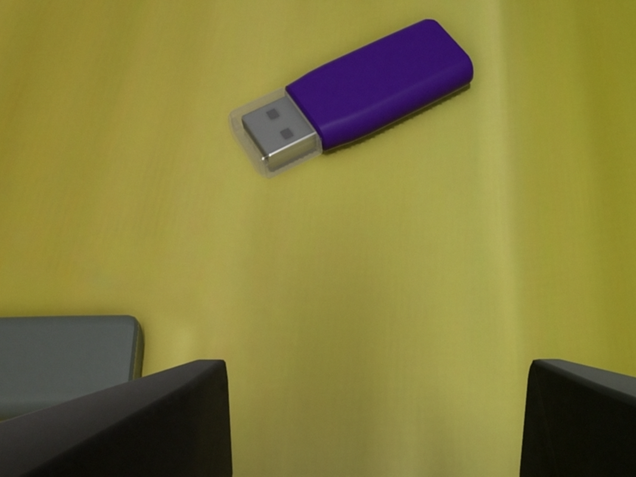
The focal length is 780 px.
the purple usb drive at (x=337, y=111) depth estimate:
164 mm
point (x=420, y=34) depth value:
176 mm
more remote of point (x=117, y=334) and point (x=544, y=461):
point (x=117, y=334)
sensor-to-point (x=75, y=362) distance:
136 mm
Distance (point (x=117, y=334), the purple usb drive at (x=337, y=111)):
64 mm
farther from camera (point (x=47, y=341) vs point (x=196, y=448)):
point (x=47, y=341)
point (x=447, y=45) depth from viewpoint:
174 mm
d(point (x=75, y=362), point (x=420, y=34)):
102 mm
